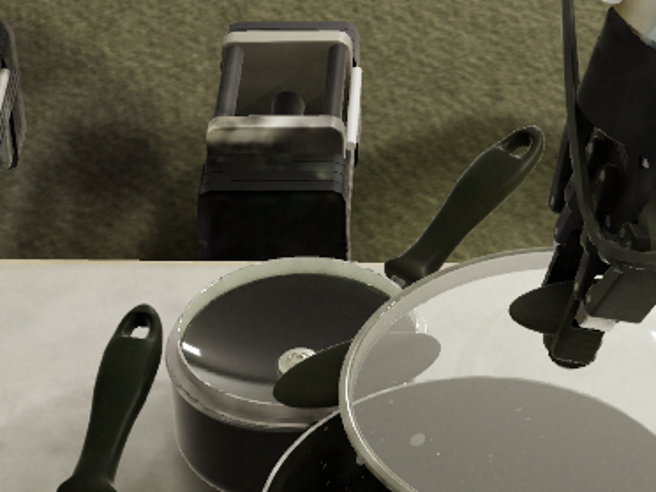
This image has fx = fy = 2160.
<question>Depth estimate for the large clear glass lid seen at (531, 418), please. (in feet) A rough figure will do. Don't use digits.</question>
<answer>three feet</answer>
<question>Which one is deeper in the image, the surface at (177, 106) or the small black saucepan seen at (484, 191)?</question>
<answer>the surface at (177, 106)</answer>
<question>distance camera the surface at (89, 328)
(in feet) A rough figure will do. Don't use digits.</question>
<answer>five feet</answer>
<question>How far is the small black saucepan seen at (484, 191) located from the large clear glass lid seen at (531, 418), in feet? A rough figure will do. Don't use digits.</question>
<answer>one foot</answer>
